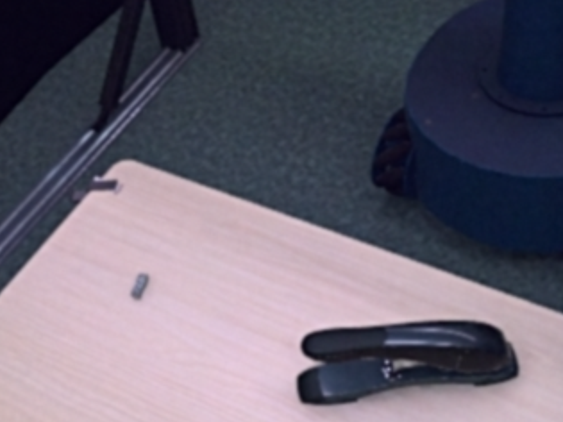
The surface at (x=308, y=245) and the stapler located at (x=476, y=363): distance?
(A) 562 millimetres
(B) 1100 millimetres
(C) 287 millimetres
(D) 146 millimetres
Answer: C
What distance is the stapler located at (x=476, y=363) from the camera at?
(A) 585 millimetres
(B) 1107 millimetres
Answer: B
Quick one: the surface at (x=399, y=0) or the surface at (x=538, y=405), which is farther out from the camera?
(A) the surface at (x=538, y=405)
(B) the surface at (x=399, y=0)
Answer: B
